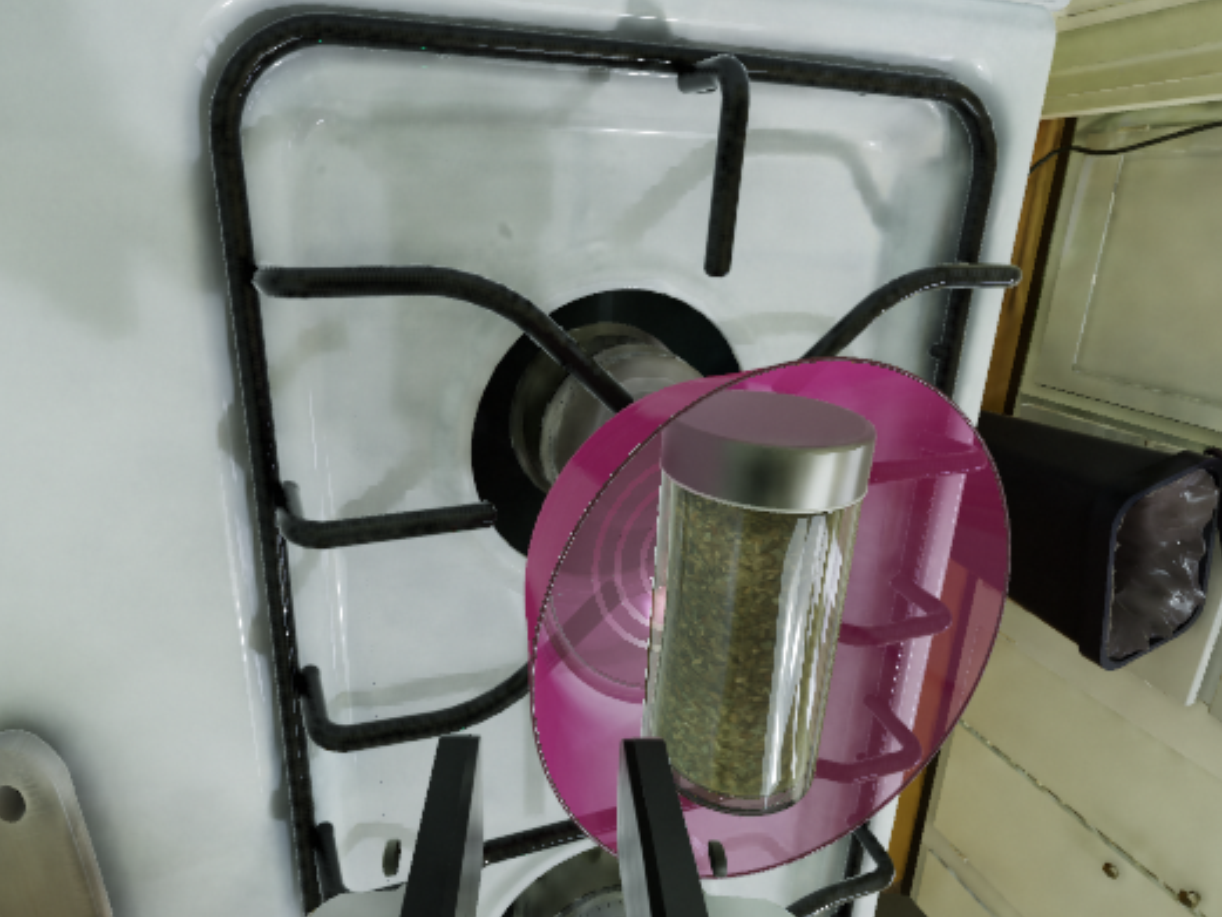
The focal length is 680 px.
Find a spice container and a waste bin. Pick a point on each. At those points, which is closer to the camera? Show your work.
Spice container: pixel (751, 585), depth ~ 13.7 cm
Waste bin: pixel (1141, 507), depth ~ 115.2 cm
Compare the depths: 13.7 < 115.2
Answer: spice container
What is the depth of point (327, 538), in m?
0.15
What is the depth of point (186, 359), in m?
0.16
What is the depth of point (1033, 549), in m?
1.19
